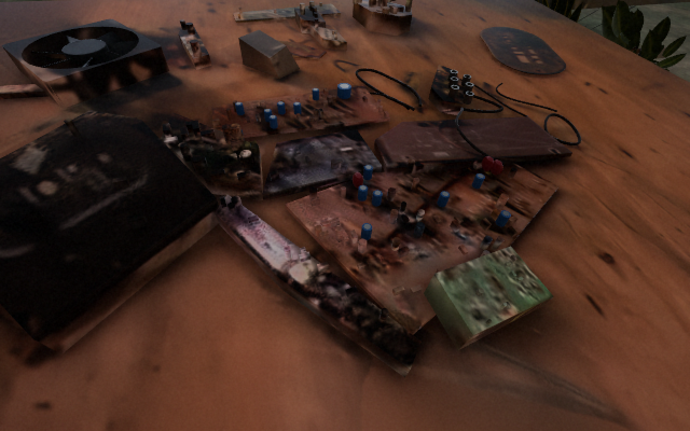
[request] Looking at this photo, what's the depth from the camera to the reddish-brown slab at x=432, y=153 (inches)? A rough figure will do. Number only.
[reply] 10
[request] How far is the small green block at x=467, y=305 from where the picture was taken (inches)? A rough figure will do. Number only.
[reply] 6
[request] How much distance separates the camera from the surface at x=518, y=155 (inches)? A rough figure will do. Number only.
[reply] 11
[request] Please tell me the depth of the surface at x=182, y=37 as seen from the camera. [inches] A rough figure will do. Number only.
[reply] 15
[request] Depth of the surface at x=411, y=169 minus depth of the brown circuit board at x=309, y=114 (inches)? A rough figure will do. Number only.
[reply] -2
